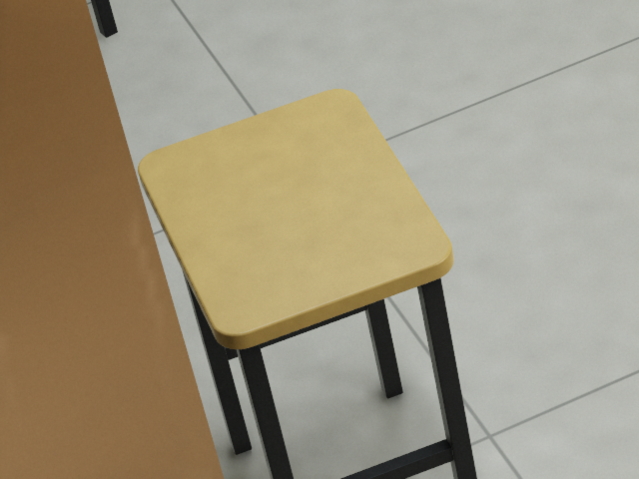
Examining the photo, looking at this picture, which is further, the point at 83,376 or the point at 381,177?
the point at 381,177

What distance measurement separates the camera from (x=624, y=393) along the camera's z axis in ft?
9.05

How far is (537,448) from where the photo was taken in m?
2.71

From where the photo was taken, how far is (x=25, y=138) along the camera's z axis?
1488 mm

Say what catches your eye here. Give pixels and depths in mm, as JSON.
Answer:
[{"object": "stool", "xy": [348, 231], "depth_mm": 2368}]

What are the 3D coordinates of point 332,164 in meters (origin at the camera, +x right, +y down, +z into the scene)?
(0.015, -0.081, 2.457)

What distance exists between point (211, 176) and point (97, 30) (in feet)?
3.69

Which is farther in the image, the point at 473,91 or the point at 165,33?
the point at 165,33

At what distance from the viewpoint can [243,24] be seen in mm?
3492

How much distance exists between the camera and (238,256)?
7.764ft

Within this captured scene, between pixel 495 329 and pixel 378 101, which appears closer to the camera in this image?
pixel 495 329

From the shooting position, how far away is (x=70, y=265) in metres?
1.56

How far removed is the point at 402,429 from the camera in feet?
9.10

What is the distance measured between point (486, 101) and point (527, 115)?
0.234 ft

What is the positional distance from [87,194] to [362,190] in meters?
0.91

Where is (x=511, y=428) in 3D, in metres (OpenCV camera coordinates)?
(0.232, 0.228, 2.745)

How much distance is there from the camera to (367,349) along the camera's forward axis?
2893 millimetres

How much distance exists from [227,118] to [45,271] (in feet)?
5.82
